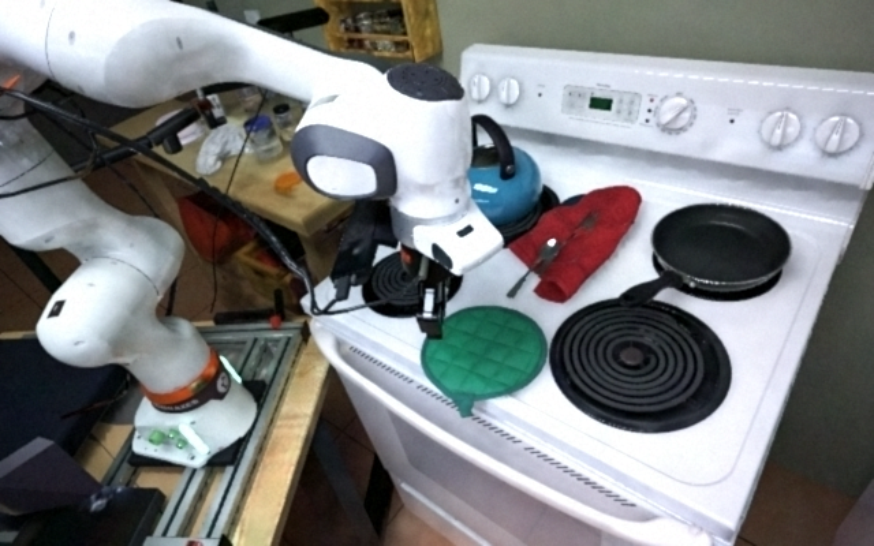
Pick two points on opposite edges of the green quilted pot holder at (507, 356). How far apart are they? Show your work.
Real span: about 19.4 cm
Edge pixels: (430, 380), (537, 324)
Span in the image = sqrt((537 - 430)^2 + (380 - 324)^2) = 121 px
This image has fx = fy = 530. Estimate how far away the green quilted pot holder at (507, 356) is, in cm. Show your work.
Depth = focal length * real span / span in the image = 530 * 19.4 / 121 = 85.0 cm
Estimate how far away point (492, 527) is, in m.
1.133
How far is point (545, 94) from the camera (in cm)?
105.6
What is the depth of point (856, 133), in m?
0.763
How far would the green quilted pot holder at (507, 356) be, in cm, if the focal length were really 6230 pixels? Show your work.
Depth = focal length * real span / span in the image = 6230 * 19.4 / 121 = 998.9 cm
